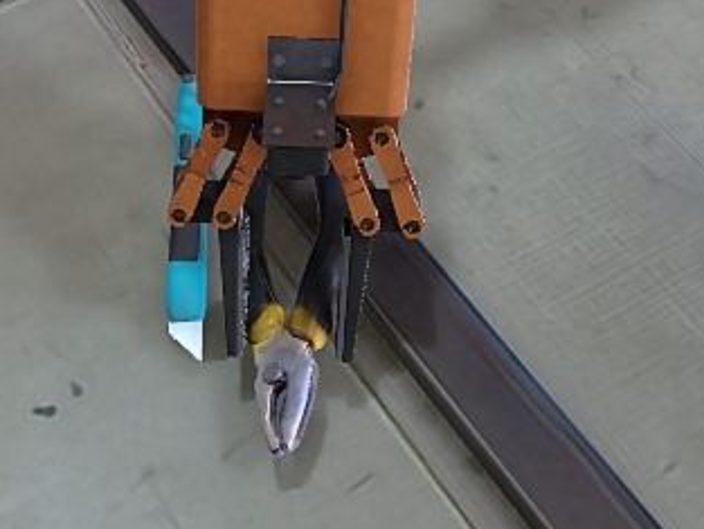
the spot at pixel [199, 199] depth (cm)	48.3
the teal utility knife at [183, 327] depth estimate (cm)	56.1
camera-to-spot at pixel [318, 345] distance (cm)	52.0
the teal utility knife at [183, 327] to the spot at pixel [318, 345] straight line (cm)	8.0
